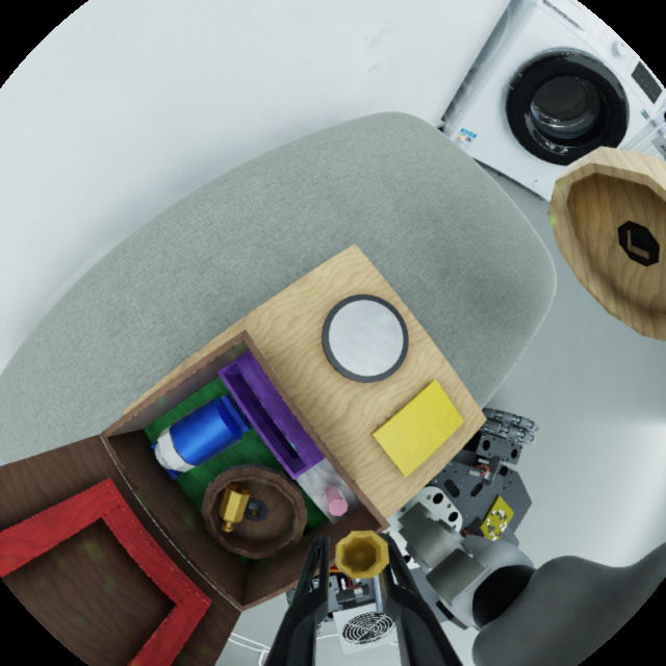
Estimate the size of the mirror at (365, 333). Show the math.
Physical size ≈ 7.1 cm
Edge pixels: (365, 294), (365, 382)
Size in pixels = 382 - 294 = 88 px
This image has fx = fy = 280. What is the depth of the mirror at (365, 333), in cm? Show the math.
Depth = focal length × physical size / size in pixels = 280 × 7.1 / 88 = 22.6 cm
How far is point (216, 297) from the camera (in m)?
0.297
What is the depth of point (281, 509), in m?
0.159
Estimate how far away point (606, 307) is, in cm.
7.4
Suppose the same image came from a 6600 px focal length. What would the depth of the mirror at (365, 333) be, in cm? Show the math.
Depth = focal length × physical size / size in pixels = 6600 × 7.1 / 88 = 532.5 cm
